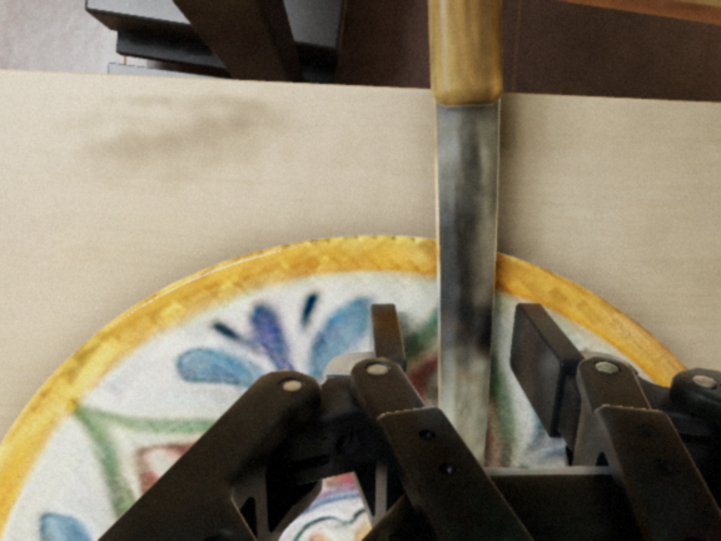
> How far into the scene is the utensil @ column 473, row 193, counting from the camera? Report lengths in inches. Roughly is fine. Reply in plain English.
From the viewpoint of this photo, the utensil @ column 473, row 193 is 6 inches away.
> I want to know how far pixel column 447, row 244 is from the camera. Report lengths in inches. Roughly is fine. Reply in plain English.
The camera depth at pixel column 447, row 244 is 6 inches.
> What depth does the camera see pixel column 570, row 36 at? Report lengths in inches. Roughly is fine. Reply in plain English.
The camera sees pixel column 570, row 36 at a depth of 43 inches.
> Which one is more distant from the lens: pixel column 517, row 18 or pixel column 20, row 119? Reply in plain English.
Out of pixel column 517, row 18 and pixel column 20, row 119, the one further from the camera is pixel column 517, row 18.
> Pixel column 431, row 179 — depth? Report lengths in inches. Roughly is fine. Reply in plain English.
Measured from the camera, pixel column 431, row 179 is 7 inches away.
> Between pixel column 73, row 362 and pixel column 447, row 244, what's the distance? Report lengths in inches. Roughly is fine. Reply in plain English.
The direct distance between pixel column 73, row 362 and pixel column 447, row 244 works out to 5 inches.
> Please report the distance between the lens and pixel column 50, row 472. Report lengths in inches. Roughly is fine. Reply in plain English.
Pixel column 50, row 472 appears at a camera distance of 7 inches.
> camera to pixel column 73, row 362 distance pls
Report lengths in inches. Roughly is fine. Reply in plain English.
The camera is separated from pixel column 73, row 362 by 7 inches.
